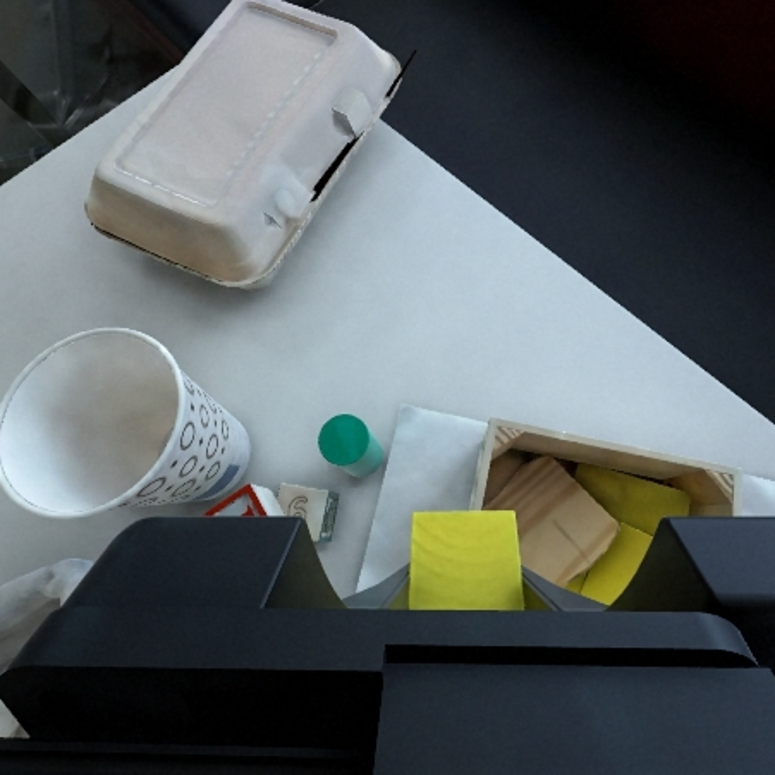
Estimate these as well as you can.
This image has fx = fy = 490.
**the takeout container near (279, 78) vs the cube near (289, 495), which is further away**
It's the takeout container.

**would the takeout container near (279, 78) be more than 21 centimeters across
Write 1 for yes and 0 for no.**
0

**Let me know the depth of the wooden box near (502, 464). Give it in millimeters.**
311 millimeters or so.

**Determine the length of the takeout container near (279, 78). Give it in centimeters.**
I'd put the takeout container near (279, 78) at 21.2 centimeters.

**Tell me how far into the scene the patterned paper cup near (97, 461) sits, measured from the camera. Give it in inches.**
Approximately 10.8 inches.

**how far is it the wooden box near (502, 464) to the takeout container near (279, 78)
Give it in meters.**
About 0.306 meters.

